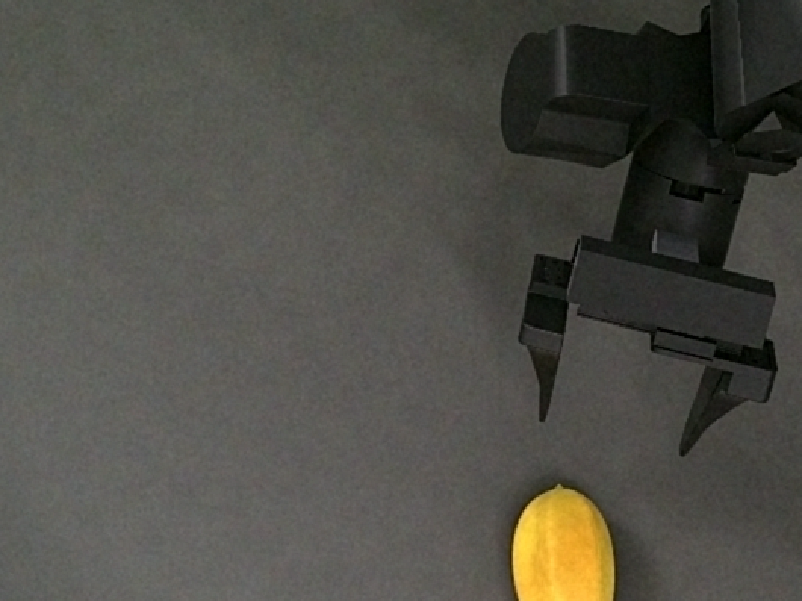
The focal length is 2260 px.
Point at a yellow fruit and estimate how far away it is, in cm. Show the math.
Position in the image: (581, 563)
Edge pixels: (513, 563), (613, 563)
Size in pixels = 613 − 513 = 100 px
Actual size ≈ 5.3 cm
Depth = focal length × actual size / size in pixels = 2260 × 5.3 / 100 = 119.8 cm
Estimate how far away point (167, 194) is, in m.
1.30
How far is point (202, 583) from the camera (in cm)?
122.1
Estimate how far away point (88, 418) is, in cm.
125.2
